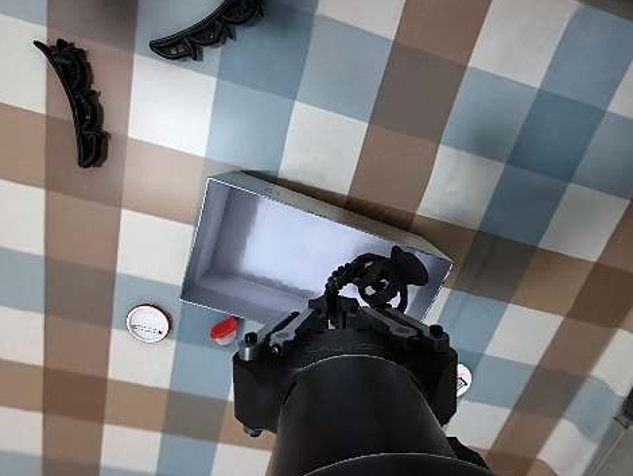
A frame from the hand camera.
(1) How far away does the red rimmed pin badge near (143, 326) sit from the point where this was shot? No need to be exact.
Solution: 29 centimetres
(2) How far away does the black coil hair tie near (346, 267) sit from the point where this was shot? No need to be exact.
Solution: 22 centimetres
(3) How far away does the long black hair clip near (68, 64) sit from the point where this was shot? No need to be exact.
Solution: 21 centimetres
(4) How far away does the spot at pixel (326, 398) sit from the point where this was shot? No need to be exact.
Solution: 7 centimetres
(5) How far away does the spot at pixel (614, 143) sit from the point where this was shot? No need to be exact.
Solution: 24 centimetres
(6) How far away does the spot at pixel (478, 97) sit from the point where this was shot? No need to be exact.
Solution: 23 centimetres
